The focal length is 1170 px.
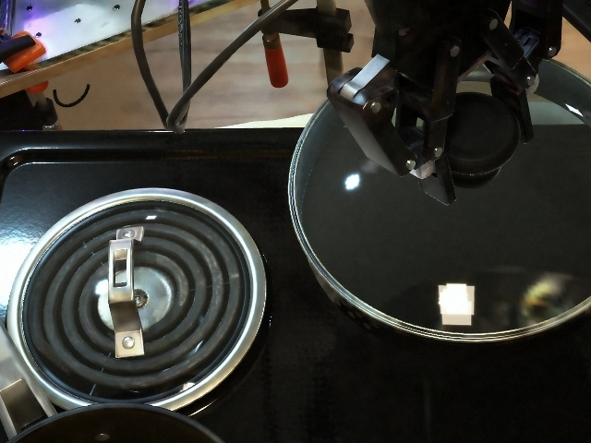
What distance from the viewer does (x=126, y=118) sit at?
2.07 m

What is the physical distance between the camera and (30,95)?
126.2cm

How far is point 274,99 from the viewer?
2.06 meters

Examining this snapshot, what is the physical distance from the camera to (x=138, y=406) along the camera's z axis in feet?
2.07

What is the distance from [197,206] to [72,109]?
132.2 centimetres

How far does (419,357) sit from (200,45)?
1.46 m

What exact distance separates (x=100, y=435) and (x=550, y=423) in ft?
0.91

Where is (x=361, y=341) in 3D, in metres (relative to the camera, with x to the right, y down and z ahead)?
(0.044, 0.079, 0.774)

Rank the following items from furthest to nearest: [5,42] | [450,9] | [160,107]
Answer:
[5,42] → [160,107] → [450,9]

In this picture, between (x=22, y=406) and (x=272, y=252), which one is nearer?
(x=22, y=406)

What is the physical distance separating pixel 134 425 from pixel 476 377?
23.0 cm

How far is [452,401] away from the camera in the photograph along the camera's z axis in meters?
0.74

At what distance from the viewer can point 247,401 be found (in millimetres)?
759

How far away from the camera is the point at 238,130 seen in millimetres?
873

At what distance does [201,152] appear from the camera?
0.87 meters

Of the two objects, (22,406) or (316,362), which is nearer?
(22,406)

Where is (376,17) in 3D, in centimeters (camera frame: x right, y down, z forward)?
(3.8, -9.6, 54.6)

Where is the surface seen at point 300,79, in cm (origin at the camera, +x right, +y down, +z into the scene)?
(0.9, -25.1, 207.3)

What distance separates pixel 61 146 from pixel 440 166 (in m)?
0.38

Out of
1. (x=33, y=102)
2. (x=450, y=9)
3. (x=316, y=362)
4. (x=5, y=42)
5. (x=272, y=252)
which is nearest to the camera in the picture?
(x=450, y=9)

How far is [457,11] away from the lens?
527 mm

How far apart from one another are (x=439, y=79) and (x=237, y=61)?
61.90 inches

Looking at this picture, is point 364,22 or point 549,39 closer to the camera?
point 549,39
